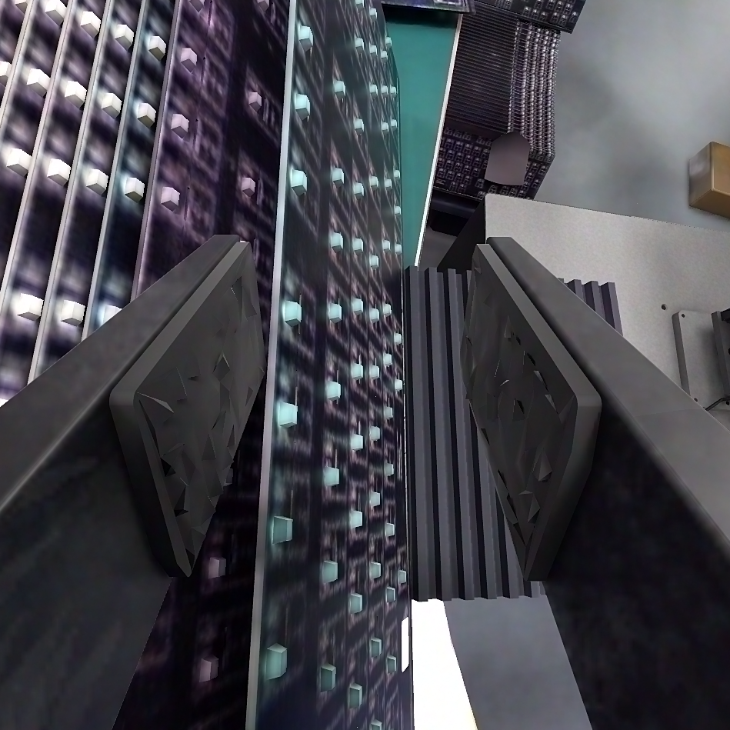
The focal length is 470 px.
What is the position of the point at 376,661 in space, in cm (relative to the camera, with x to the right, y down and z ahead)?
(0.3, 8.1, 12.7)

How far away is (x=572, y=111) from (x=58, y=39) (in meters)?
1.557

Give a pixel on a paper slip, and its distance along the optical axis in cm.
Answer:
[508, 165], 91.9 cm

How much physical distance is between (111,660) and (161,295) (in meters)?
0.035

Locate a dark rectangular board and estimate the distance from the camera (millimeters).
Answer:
[346, 145], 136 millimeters

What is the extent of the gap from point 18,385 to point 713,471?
0.097 m

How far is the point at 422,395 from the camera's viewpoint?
0.205 m

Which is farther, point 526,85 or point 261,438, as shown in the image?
point 526,85

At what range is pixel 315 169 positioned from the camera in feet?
0.354

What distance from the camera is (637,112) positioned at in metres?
1.387

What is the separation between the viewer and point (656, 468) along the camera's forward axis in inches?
1.19

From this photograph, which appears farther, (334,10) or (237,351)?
(334,10)

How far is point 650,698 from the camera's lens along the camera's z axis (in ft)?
0.101

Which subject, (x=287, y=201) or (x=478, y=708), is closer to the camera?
(x=287, y=201)

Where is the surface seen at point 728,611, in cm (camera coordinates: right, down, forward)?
(1.9, 1.3, 2.4)

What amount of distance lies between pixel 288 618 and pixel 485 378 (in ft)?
0.169

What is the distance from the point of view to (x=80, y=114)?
0.098m

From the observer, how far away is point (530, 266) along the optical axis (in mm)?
62

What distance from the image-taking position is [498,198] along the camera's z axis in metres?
0.819
